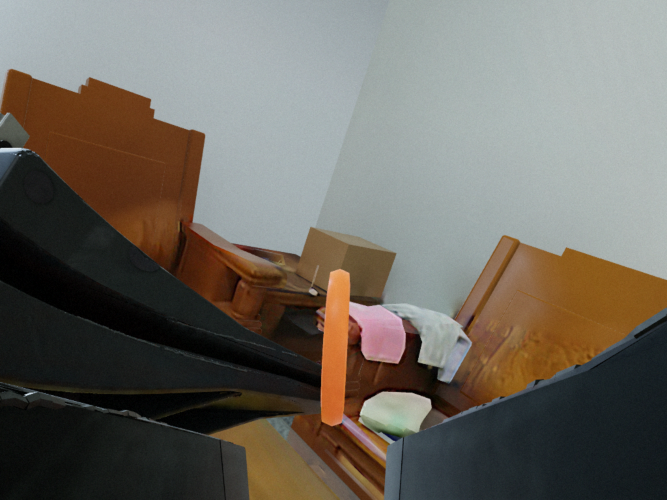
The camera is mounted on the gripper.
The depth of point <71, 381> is 11.7 centimetres.
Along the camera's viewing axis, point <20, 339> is 11.0 centimetres out.
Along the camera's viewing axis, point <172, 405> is 15.3 centimetres out.
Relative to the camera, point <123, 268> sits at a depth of 13.6 centimetres.
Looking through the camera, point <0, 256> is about 12.5 centimetres away.
